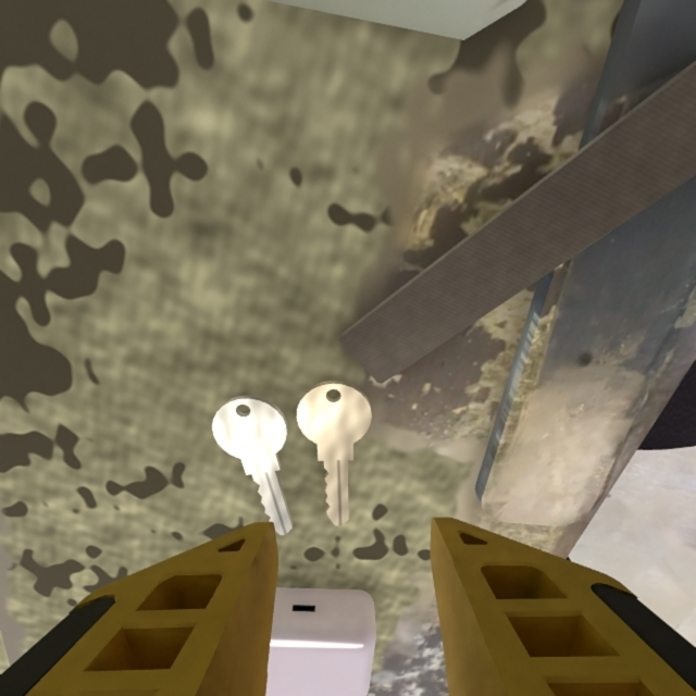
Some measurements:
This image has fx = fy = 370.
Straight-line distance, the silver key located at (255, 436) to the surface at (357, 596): 8.5 centimeters.
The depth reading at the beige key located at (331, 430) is 12.6 centimeters.
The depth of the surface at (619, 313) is 10.7 centimeters.
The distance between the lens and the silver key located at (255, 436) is 12.7 centimeters.
